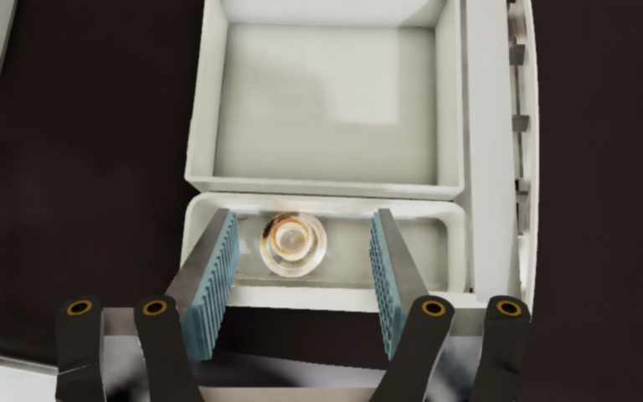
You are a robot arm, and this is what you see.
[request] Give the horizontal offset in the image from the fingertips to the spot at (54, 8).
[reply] From here, 14.0 cm left.
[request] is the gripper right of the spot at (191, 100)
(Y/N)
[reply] Y
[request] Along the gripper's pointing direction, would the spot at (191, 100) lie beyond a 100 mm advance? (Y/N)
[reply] N
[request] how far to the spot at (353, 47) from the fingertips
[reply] That's about 11.7 cm.
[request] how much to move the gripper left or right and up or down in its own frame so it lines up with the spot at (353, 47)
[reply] You'd move 2.5 cm right and 6.2 cm up.
